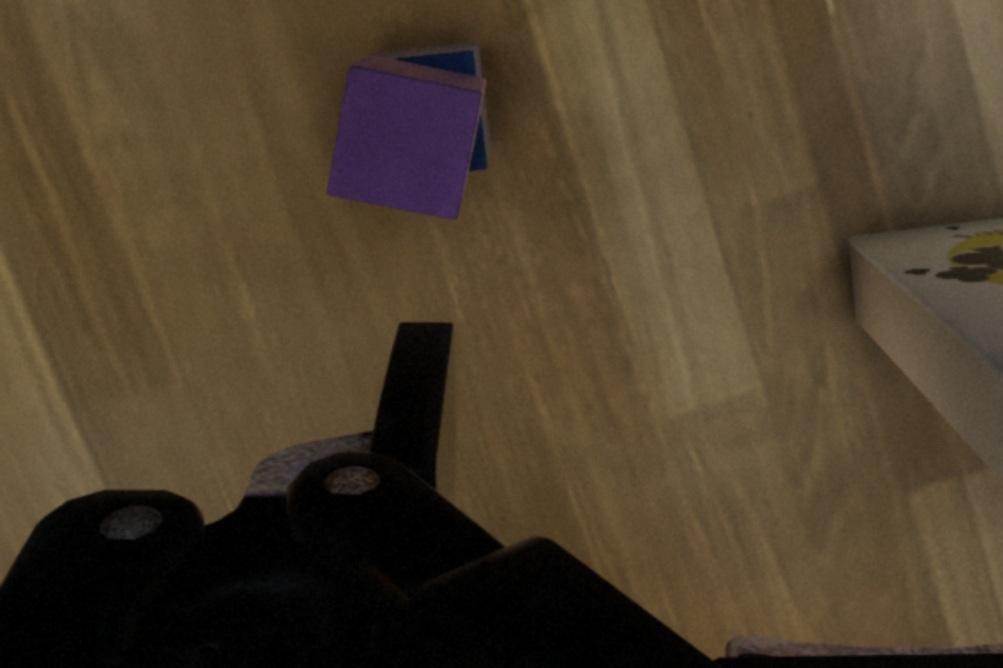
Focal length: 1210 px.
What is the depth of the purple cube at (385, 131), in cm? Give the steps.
Actual size: about 2.6 cm
Edges: (338, 122), (473, 149)
Size in the image = sqrt((473 - 338)^2 + (149 - 122)^2) = 138 px
Depth = focal length * actual size / size in the image = 1210 * 2.6 / 138 = 22.8 cm
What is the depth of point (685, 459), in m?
0.30
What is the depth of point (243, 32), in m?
0.28
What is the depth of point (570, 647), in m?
0.08
